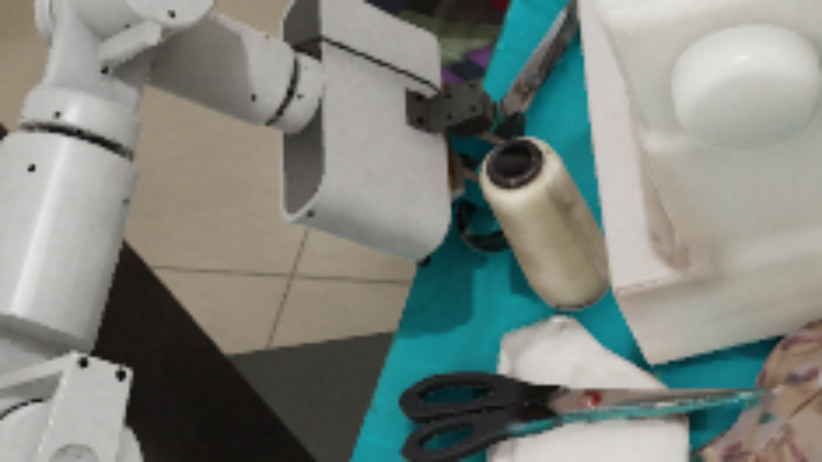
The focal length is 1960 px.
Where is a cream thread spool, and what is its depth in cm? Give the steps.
Pixel: (519, 201)
Opposite edges: (511, 242), (587, 203)
Size in pixels = √((587 - 511)² + (242 - 203)²) = 85 px
True size ≈ 5.1 cm
Distance = focal length · true size / size in pixels = 1960 · 5.1 / 85 = 117.6 cm
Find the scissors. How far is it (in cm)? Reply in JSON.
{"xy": [505, 400], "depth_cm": 115.8}
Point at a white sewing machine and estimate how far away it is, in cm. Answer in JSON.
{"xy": [743, 29], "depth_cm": 92.1}
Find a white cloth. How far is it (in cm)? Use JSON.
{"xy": [596, 446], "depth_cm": 113.5}
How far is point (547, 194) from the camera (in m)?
1.118
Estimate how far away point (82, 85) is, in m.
1.006
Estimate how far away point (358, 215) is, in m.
1.102
